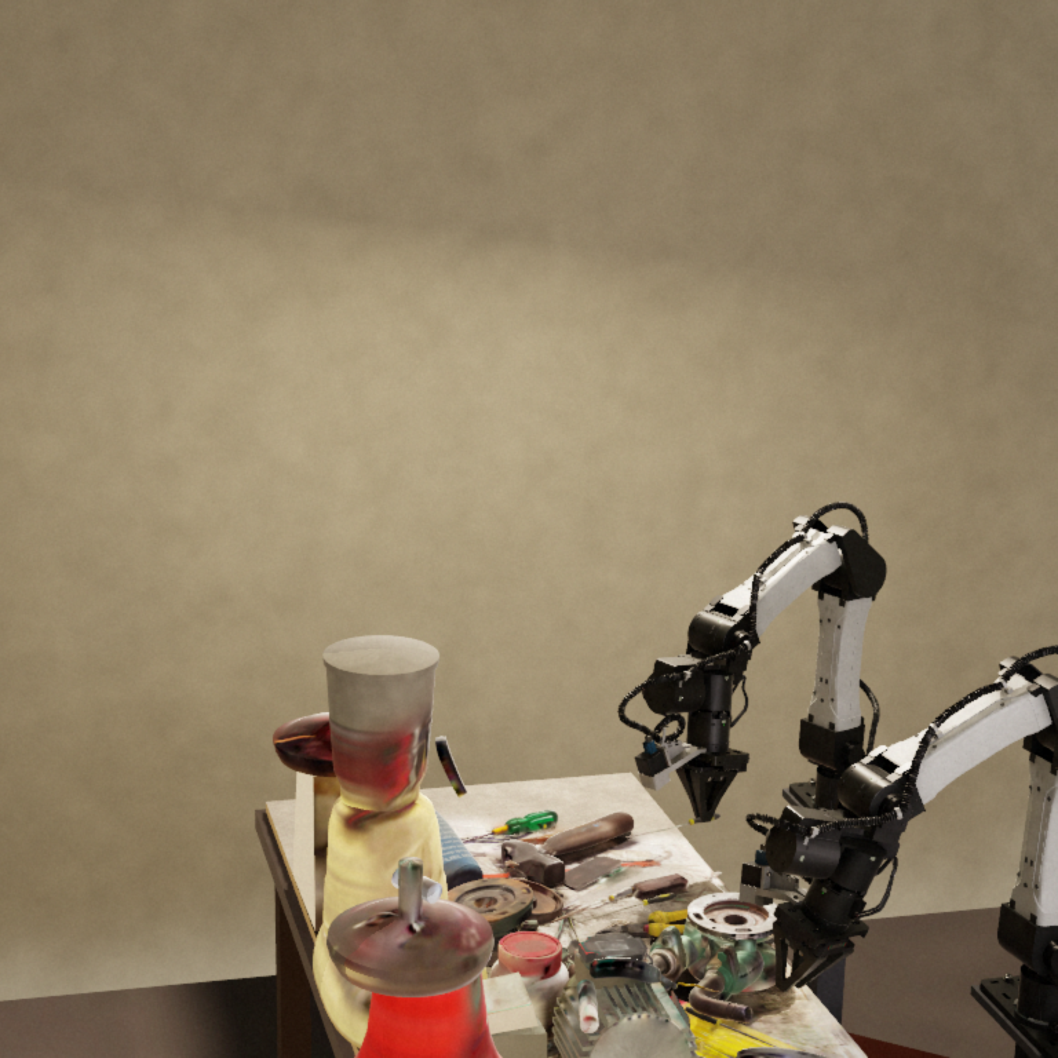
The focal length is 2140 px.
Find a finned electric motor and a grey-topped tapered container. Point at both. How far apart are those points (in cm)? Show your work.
Finned electric motor: pixel (599, 1010), depth ≈ 234.9 cm
Grey-topped tapered container: pixel (385, 683), depth ≈ 249.6 cm
Offset in the image plane ≈ 41.9 cm
Depth offset = 249.6 - 234.9 = 14.7 cm
Straight-line distance = √(offset in the image plane² + depth offset²) = √(41.9² + 14.7²) = 44.4 cm
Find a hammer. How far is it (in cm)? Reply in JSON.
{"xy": [544, 856], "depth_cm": 293.4}
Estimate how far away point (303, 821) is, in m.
2.830
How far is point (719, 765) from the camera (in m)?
2.842
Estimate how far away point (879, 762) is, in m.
2.375
